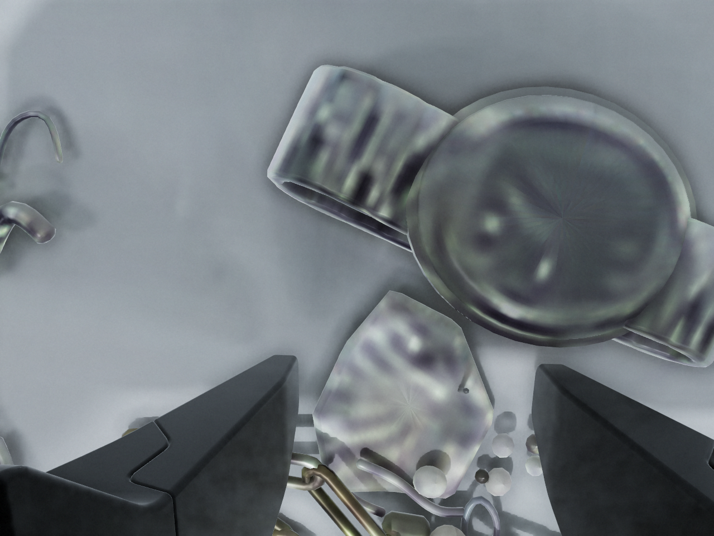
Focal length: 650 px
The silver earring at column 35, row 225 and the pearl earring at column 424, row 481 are 3.2 inches apart.
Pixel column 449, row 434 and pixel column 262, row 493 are 1.7 inches apart.
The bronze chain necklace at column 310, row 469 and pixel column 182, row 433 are 1.8 inches apart.
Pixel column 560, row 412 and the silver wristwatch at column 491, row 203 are 1.3 inches apart.
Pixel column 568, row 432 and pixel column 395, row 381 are 1.4 inches apart.
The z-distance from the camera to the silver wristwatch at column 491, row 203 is 3.9 inches.
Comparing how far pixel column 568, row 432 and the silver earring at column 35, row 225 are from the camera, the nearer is pixel column 568, row 432.
